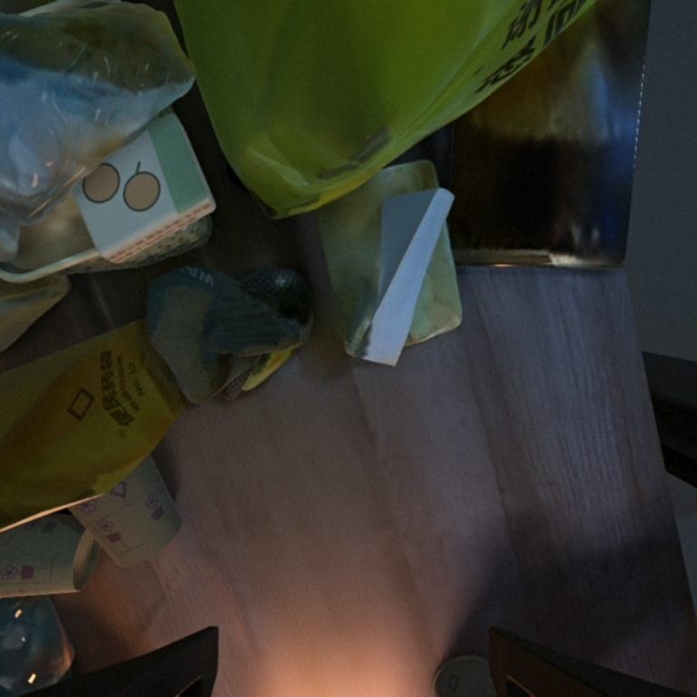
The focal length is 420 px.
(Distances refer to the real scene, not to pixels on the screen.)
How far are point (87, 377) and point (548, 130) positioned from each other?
36.4 centimetres

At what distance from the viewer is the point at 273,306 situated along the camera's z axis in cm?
29.9

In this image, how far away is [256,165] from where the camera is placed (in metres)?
0.212

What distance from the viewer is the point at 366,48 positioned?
0.439ft

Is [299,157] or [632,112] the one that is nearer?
[299,157]

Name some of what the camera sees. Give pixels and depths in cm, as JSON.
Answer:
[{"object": "small white rectangular package", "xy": [150, 169], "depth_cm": 20.5}, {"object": "pale green tissue pack", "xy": [373, 254], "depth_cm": 30.0}, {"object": "grey glove", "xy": [191, 319], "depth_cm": 30.0}]

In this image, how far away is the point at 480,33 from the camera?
5.91 inches

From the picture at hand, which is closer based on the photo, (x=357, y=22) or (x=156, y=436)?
(x=357, y=22)

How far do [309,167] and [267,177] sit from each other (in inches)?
1.70

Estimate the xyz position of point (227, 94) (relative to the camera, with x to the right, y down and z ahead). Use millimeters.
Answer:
(-61, -127, 210)

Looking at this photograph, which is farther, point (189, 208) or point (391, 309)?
point (391, 309)

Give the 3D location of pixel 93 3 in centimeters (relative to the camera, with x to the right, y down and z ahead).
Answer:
(-13.0, -17.6, 21.4)

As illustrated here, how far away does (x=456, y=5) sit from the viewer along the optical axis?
13.6 centimetres

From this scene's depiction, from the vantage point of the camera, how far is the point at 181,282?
29.6 cm

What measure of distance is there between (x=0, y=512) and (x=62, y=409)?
6.5 cm

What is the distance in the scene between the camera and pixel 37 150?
173mm

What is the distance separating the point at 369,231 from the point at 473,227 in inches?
3.48

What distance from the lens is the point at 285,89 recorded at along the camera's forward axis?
6.24 inches
